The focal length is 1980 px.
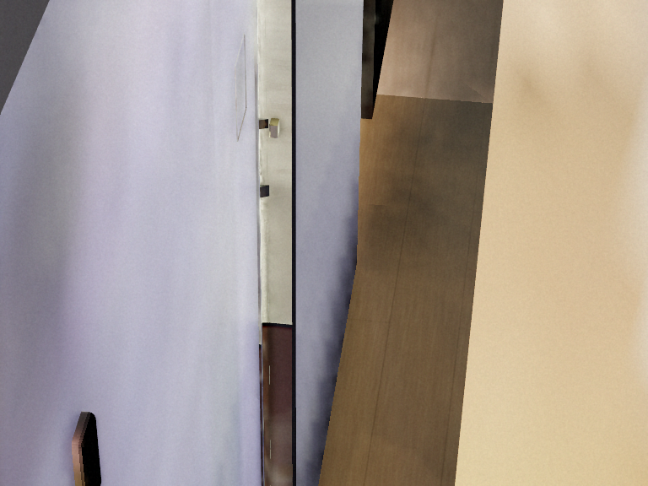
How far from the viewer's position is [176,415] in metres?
2.235

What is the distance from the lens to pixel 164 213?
204.4 cm

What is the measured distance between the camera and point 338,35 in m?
3.275

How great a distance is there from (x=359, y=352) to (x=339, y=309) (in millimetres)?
166

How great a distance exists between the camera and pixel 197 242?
7.466ft

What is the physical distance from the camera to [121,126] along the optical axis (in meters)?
1.777

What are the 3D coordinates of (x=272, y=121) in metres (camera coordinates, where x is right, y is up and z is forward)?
(-0.072, 0.169, 2.748)

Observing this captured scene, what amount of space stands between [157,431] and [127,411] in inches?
7.38

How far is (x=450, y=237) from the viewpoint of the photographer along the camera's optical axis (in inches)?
164.95

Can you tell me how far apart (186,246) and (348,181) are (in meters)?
1.531

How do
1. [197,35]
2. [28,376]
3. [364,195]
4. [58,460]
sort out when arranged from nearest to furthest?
1. [28,376]
2. [58,460]
3. [197,35]
4. [364,195]

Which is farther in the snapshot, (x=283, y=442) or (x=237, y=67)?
(x=283, y=442)

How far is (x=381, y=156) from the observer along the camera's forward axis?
14.465 ft

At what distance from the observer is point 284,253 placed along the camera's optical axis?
290.6cm

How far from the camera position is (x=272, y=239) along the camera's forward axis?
289.2 cm

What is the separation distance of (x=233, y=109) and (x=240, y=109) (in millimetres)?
69

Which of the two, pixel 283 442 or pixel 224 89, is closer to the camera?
pixel 224 89

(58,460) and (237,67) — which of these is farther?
(237,67)

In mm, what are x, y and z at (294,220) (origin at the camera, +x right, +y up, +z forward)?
(-42, 32, 2852)

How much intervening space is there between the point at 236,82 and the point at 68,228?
3.004 feet

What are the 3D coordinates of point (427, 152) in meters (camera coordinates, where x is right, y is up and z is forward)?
(0.230, 0.202, 4.423)

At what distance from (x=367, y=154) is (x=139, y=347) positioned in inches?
97.79

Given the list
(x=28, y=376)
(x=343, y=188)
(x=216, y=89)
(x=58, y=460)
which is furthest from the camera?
(x=343, y=188)
